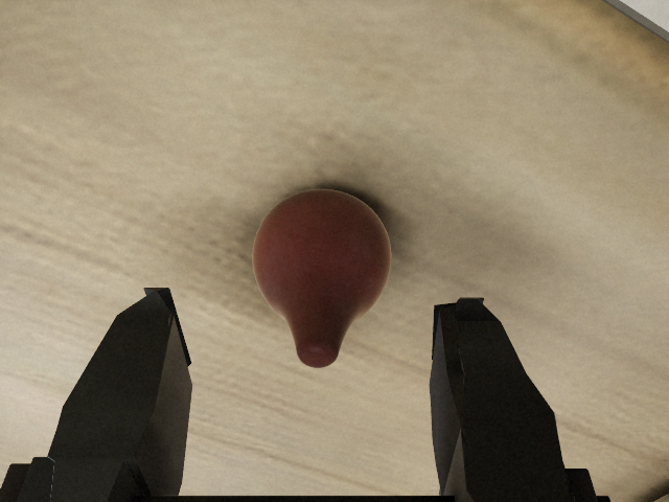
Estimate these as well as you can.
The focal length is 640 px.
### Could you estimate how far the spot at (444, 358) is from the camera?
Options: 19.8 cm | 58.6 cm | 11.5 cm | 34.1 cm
11.5 cm

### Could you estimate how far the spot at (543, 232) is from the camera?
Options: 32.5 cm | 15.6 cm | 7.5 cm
15.6 cm

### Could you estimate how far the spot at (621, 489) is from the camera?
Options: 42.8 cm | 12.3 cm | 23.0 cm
23.0 cm

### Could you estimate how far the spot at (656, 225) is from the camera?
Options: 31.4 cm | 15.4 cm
15.4 cm

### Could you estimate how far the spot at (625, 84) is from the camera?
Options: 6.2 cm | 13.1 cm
13.1 cm

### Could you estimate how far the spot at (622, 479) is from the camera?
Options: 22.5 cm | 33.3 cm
22.5 cm

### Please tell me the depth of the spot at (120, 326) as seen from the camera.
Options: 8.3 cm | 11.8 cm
11.8 cm

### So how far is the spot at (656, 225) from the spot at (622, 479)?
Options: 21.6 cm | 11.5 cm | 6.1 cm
11.5 cm

